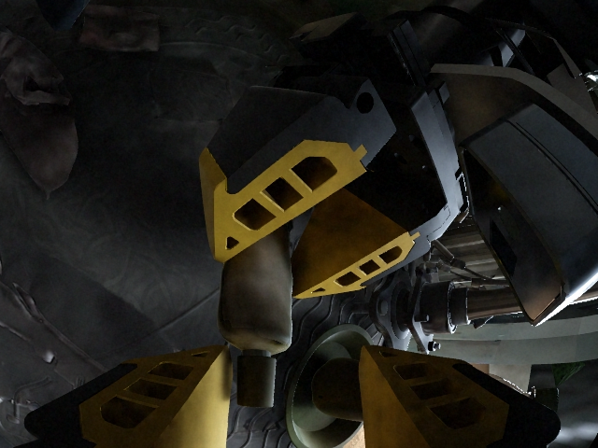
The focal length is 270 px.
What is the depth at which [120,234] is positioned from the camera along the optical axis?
0.139 m

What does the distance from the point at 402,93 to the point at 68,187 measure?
17.9 centimetres

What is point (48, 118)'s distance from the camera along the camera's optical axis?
0.100 metres

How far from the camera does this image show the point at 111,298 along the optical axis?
5.02 inches

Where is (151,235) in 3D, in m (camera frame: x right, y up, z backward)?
(-0.095, -0.008, -0.153)

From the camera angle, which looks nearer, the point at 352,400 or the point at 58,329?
the point at 58,329

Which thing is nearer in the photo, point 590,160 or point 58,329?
point 590,160

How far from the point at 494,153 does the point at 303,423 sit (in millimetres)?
255

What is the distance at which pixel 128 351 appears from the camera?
12.6 centimetres

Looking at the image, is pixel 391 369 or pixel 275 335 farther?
pixel 275 335

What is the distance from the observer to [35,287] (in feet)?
0.310

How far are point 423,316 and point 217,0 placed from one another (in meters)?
0.417

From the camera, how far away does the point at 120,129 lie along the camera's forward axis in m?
0.146

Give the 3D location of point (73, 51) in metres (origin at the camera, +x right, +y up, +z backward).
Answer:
(-0.169, 0.129, -0.117)

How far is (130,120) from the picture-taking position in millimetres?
151

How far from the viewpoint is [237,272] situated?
0.303ft

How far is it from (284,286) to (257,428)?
159 millimetres
